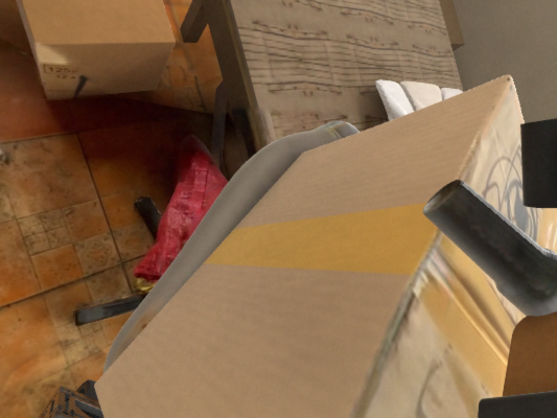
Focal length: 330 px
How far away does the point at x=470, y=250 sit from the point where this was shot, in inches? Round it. 4 in
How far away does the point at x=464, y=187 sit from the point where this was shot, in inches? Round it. 4 in
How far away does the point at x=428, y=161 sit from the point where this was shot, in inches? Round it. 8 in
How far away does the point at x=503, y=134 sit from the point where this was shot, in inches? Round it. 8 in
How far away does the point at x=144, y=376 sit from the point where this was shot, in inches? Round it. 8 in
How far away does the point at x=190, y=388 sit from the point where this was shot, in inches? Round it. 7 in
